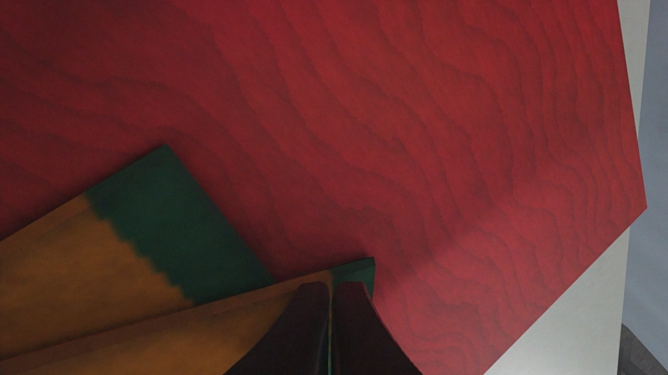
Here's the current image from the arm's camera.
Say which is more distant from the camera: the spot at pixel (531, 60) or the spot at pixel (366, 305).

That's the spot at pixel (531, 60).

Say the depth of the spot at pixel (526, 160). No need to be exact.

Maybe 15 cm.

How far away does the spot at pixel (178, 241) sit from the point where this was shot? No need to be exact.

Estimated at 9 cm.

Depth-wise, the spot at pixel (392, 8) or the spot at pixel (466, 283): which comes first?

The spot at pixel (392, 8) is nearer.

If I'm looking through this camera, how far away is the spot at pixel (634, 177)? No need to be exact.

Around 19 cm.

In three-dimensional space, how far apart are the spot at pixel (466, 283) and the spot at pixel (526, 160)? No need to be exact.

roughly 4 cm

Can you estimate how far the spot at pixel (634, 177) is from the spot at pixel (392, 8)? No need to be exact.

Straight line: 13 cm.

